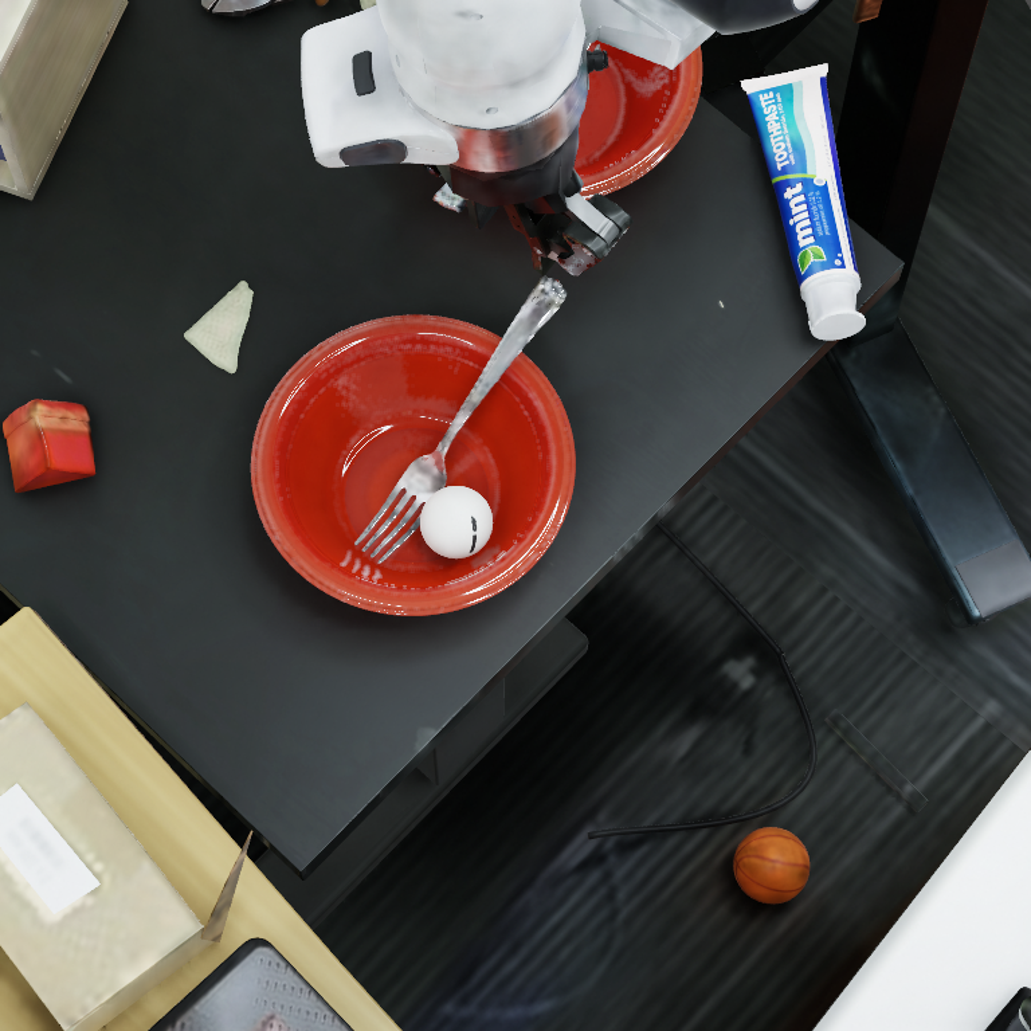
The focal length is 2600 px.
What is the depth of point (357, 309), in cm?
149.9
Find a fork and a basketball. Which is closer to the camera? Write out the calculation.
Fork: pixel (427, 482), depth ~ 144.7 cm
Basketball: pixel (779, 879), depth ~ 207.0 cm
Comparison: 144.7 < 207.0
Closer: fork
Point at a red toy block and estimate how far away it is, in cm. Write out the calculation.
Location: (51, 446)
Edge pixels: (41, 400), (58, 483)
Apparent size = sqrt((58 - 41)**2 + (483 - 400)**2) = 85 px
Actual size ~ 4.9 cm
Depth = focal length * actual size / apparent size = 2600 * 4.9 / 85 = 149.9 cm
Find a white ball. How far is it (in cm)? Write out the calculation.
Location: (461, 516)
Edge pixels: (456, 485), (456, 558)
Apparent size = 558 - 485 = 73 px
Actual size ~ 3.9 cm
Depth = focal length * actual size / apparent size = 2600 * 3.9 / 73 = 138.9 cm
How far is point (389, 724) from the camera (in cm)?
141.2
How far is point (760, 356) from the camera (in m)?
1.490
